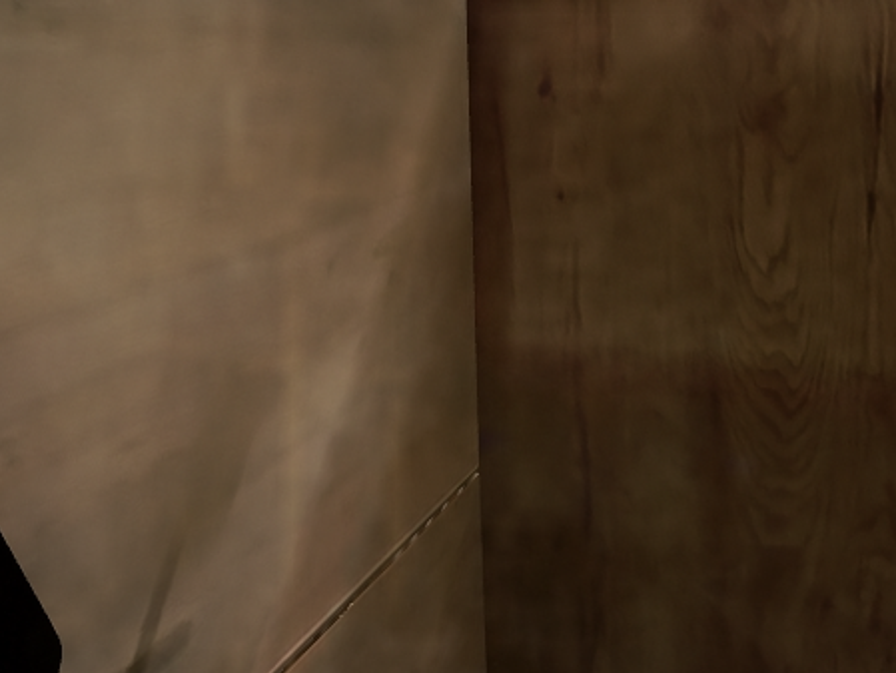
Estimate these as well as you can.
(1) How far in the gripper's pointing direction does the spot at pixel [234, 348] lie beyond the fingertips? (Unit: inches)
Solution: roughly 11.9in
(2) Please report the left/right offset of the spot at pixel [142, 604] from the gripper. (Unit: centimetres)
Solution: 16.6cm to the left
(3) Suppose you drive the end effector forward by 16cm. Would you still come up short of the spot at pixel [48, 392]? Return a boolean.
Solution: true
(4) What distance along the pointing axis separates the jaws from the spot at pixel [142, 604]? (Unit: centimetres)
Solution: roughly 19.1cm
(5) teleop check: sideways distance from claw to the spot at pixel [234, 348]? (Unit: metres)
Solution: 0.144m to the left
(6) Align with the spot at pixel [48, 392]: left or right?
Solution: left
